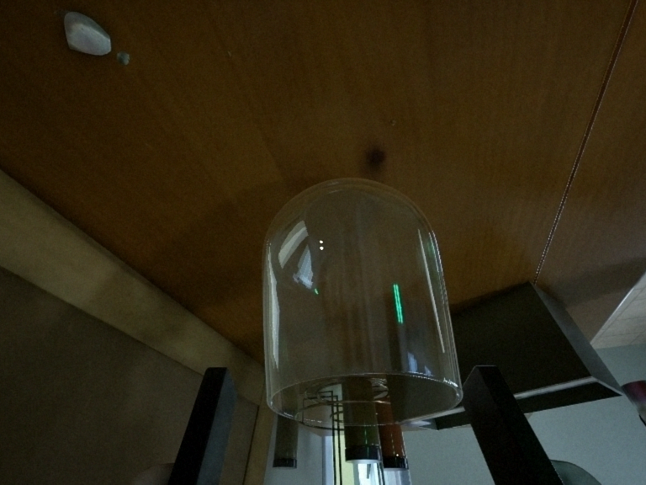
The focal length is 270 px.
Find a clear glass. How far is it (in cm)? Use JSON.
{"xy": [331, 316], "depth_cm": 8.7}
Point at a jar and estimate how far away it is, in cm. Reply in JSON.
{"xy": [282, 444], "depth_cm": 49.2}
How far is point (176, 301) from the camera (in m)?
0.25
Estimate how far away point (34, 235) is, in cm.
16.4
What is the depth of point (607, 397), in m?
0.21
